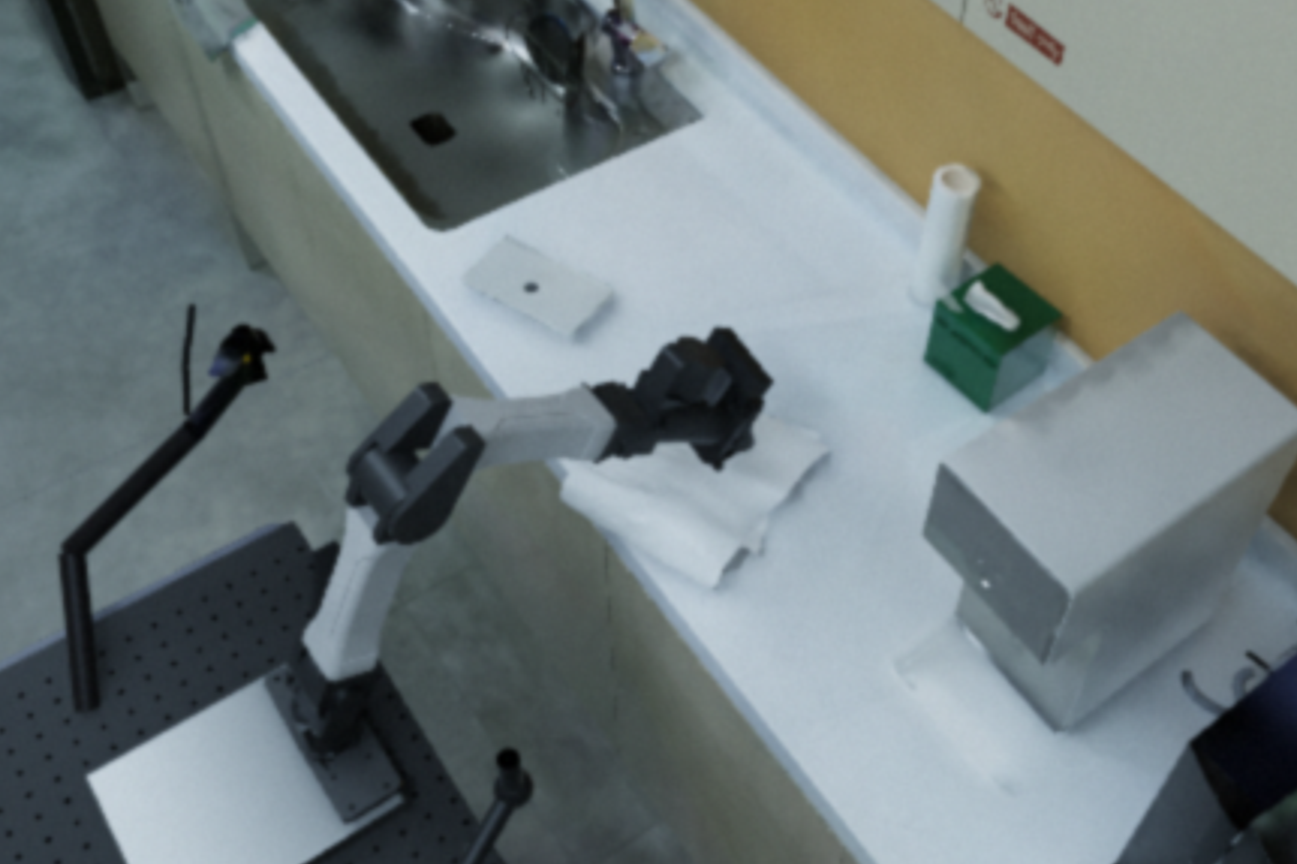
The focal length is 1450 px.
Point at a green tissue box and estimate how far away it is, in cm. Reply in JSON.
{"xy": [1000, 356], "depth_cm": 176.8}
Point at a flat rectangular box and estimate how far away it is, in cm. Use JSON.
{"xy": [549, 293], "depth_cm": 191.6}
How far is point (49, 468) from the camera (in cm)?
272.8
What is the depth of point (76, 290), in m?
3.021
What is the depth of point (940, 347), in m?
1.860
